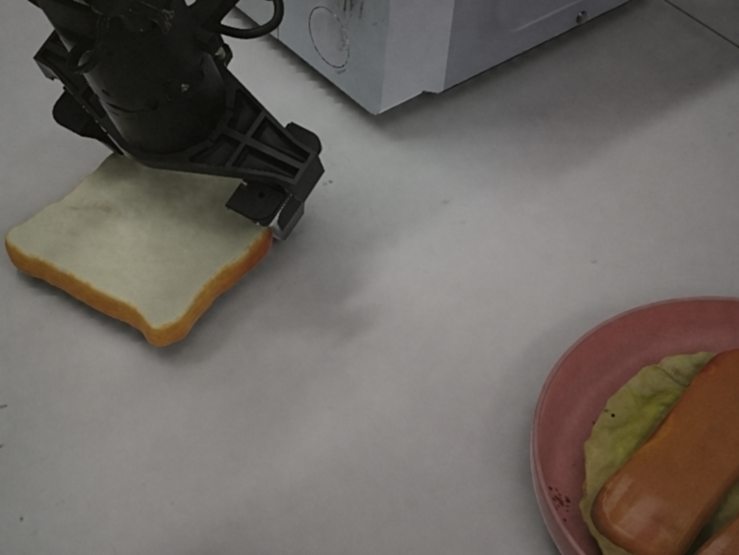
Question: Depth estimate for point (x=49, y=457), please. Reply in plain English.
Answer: Maybe 695 mm.

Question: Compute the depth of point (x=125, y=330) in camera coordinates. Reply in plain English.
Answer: I'd say 755 mm.

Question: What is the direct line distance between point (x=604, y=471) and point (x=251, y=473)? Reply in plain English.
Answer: Just about 163 mm.

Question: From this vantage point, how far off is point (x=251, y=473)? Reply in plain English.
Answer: It's 696 mm away.

